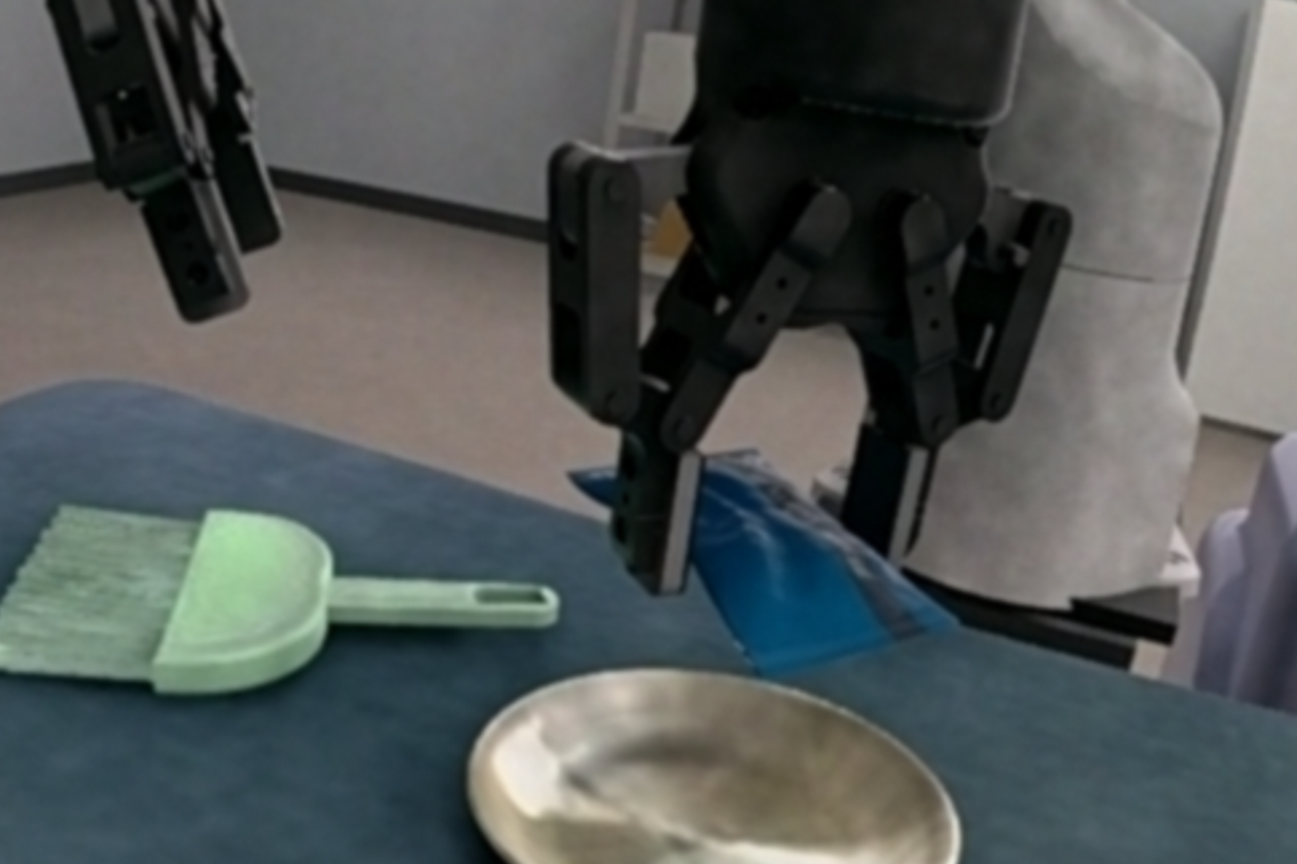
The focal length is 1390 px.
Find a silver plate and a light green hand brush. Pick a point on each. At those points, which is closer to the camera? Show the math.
Silver plate: pixel (677, 843), depth ≈ 37.7 cm
Light green hand brush: pixel (94, 597), depth ≈ 44.2 cm
Comparison: 37.7 < 44.2
Answer: silver plate
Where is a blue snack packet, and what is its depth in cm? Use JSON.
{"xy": [766, 587], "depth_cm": 32.6}
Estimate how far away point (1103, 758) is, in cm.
45.4
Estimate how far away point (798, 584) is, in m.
0.330
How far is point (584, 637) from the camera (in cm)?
49.1
